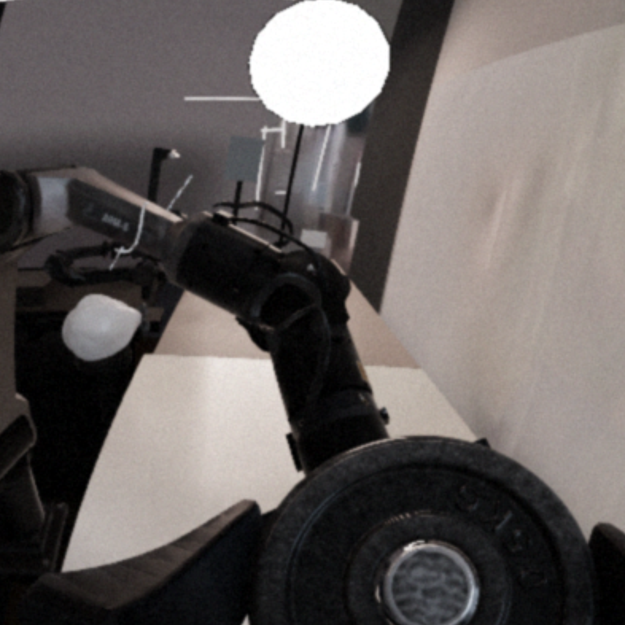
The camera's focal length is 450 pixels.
<question>Please tell me the depth of the white rounded blob located at (86, 322) as seen from the camera. (Unit: metres)</question>
<answer>1.025</answer>
<question>What's the distance from my viewpoint to the point at (210, 368) in metres?</question>
<answer>1.059</answer>
<question>Please report how much more distance separates the camera from the point at (27, 345) than from the silver dumbbell bar located at (415, 592). (Unit: metres)</question>
<answer>1.490</answer>
<question>What's the straight distance from the white rounded blob located at (86, 322) over to the point at (27, 345) in metres?</question>
<answer>0.810</answer>
<question>Which one's nearer, the point at (250, 438) or the point at (245, 531)?</question>
<answer>point at (245, 531)</answer>
<question>how far away is the point at (217, 342) from the camera in this shot
(Unit: metres)</question>
<answer>1.212</answer>
<question>Which one is more in the foreground, the point at (361, 506) or the point at (407, 366)?</question>
<answer>point at (361, 506)</answer>
